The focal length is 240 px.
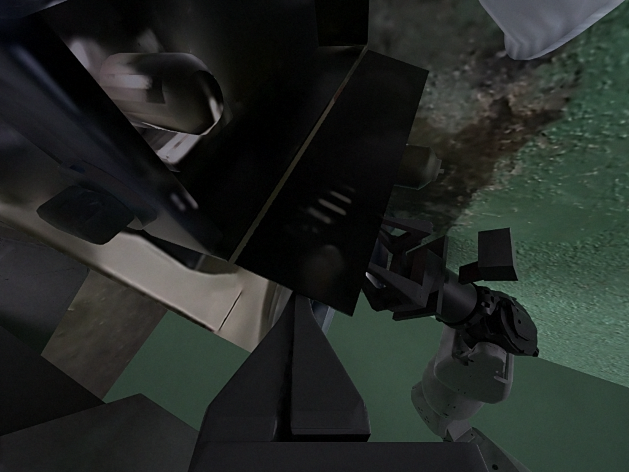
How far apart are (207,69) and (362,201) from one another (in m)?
0.096

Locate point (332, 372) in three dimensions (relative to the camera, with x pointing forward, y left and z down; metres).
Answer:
(0.071, -0.005, 0.041)

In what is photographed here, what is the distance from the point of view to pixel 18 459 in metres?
0.198

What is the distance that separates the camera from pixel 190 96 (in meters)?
0.085

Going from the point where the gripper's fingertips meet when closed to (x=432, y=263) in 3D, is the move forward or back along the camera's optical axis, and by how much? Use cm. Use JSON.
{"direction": "forward", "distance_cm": 12.4}

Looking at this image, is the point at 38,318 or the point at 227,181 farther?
the point at 38,318

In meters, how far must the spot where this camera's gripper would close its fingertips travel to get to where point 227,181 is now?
0.079

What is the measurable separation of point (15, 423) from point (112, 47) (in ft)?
1.272

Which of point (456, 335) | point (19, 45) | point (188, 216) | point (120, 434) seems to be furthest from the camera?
point (456, 335)

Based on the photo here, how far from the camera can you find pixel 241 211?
5.11 inches

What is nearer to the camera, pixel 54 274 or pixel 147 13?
pixel 147 13

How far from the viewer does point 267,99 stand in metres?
0.188

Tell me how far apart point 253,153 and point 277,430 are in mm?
146

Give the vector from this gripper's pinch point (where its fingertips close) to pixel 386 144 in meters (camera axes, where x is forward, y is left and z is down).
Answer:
(0.031, -0.059, -0.095)

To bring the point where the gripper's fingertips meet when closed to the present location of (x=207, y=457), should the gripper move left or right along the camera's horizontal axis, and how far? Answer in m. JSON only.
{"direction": "left", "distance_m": 0.017}

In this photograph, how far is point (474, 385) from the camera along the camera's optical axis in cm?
33.8

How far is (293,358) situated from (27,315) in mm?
859

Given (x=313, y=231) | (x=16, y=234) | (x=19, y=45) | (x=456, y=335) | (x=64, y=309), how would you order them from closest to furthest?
(x=19, y=45)
(x=313, y=231)
(x=456, y=335)
(x=16, y=234)
(x=64, y=309)

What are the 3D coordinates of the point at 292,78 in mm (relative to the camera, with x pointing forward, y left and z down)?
(210, 19, -140)

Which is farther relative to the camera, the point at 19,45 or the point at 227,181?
the point at 227,181

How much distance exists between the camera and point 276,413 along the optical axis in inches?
2.46

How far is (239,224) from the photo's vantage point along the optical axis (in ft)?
0.409

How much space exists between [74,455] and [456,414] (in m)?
0.543

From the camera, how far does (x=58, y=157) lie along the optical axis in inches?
3.36

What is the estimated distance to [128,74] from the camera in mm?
86

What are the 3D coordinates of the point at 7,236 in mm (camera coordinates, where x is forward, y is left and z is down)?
(518, 673, 1)

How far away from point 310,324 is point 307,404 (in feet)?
0.107
